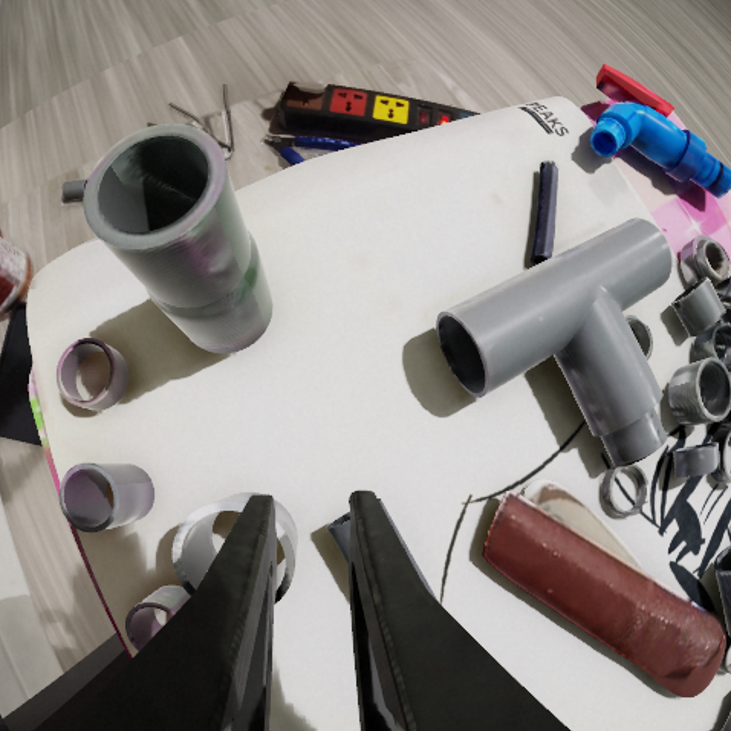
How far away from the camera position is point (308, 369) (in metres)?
0.173

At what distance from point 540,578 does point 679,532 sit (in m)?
0.086

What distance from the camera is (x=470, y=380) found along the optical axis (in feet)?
0.568

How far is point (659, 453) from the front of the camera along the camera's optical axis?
182 millimetres

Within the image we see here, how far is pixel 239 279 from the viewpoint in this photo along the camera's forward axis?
0.125 m

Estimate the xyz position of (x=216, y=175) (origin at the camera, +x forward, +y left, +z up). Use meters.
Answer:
(0.091, 0.032, 0.042)

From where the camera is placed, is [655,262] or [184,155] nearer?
[184,155]

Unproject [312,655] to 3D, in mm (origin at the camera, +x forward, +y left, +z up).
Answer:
(150, 18, -111)

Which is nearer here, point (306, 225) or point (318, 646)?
point (318, 646)

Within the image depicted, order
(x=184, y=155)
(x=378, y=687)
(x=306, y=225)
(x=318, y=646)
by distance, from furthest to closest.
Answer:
1. (x=306, y=225)
2. (x=318, y=646)
3. (x=184, y=155)
4. (x=378, y=687)

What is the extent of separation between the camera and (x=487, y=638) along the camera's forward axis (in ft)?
0.519

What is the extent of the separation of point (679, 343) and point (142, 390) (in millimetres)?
249

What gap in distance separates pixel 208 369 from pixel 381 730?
137 mm

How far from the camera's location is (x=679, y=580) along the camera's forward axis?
170mm

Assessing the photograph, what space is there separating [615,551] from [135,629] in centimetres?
18.9

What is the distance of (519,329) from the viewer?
148 mm

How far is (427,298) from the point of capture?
184 millimetres
